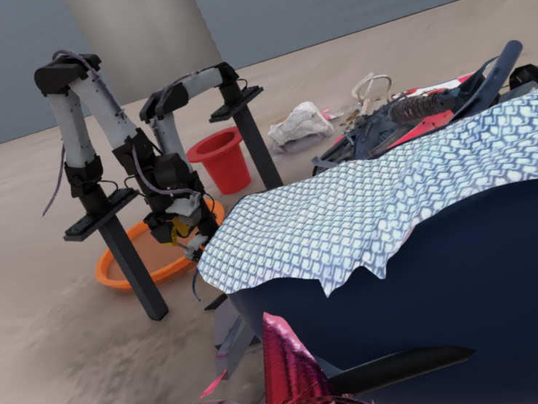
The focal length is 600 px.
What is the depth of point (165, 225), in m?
1.397
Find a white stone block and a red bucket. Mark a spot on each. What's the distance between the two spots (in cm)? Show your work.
White stone block: at (309, 131), depth ~ 225.9 cm
Red bucket: at (217, 163), depth ~ 211.2 cm
Gap in the image plane ~ 36.7 cm
Depth gap = 225.9 - 211.2 = 14.7 cm
Distance = sqrt(gap in the image plane**2 + depth gap**2) = sqrt(36.7**2 + 14.7**2) = 39.5 cm
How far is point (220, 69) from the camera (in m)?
1.840
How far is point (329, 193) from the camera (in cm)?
104.9
